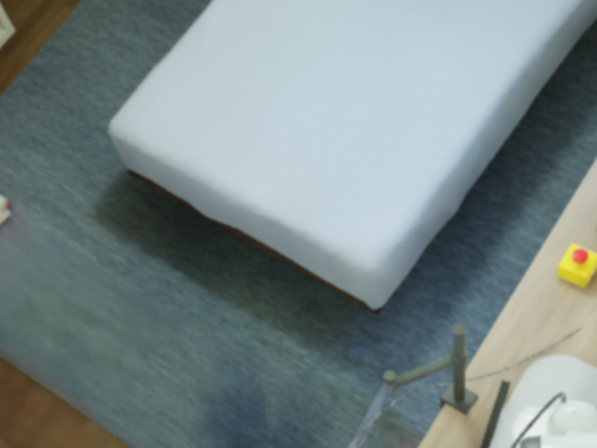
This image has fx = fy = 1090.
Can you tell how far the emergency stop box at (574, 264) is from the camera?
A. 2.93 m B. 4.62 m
A. 2.93 m

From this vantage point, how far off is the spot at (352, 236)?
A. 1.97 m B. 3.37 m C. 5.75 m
B. 3.37 m

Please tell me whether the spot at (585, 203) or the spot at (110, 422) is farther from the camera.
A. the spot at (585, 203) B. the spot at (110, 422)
B. the spot at (110, 422)

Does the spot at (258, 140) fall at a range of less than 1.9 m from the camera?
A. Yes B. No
B. No

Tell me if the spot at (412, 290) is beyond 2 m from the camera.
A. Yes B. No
A. Yes

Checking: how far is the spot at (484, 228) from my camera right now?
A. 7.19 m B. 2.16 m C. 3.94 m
C. 3.94 m

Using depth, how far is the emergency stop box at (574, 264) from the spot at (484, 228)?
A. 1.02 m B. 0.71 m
A. 1.02 m

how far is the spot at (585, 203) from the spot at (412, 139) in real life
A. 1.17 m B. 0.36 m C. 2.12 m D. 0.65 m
D. 0.65 m

